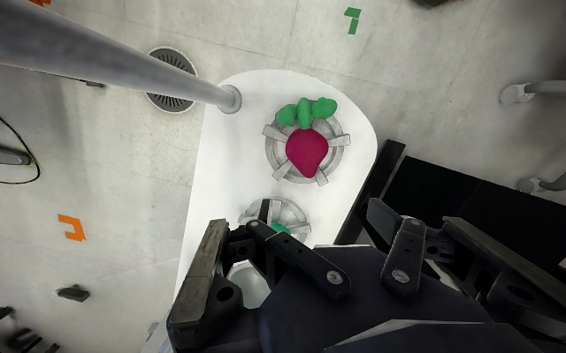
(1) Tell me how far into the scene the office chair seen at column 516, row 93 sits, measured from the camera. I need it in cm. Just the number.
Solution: 58.6
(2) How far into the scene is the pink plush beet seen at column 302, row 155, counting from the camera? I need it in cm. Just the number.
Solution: 24.3
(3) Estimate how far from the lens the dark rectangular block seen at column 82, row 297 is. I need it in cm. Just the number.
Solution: 110.2
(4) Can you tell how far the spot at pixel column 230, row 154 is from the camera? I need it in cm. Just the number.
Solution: 31.6
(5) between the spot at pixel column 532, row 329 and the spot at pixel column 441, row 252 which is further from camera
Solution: spot at pixel column 441, row 252
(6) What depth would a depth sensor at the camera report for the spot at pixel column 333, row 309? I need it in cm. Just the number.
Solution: 6.2
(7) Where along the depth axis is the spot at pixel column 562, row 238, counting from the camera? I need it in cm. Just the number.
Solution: 64.7
